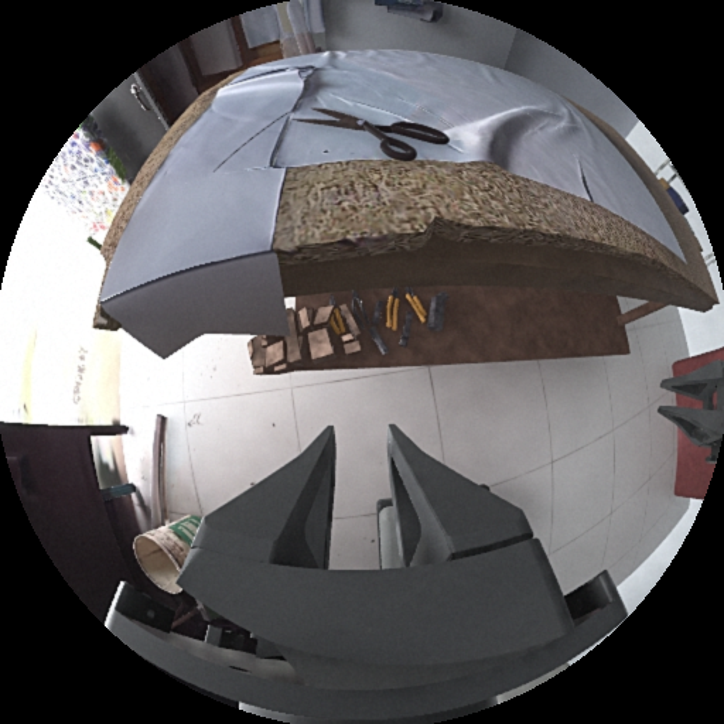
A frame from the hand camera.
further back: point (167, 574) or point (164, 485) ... point (164, 485)
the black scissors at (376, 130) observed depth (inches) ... 9.7
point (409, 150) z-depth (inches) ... 9.6
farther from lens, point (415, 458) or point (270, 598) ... point (415, 458)
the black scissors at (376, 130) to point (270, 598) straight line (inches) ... 16.6
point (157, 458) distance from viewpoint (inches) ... 38.1
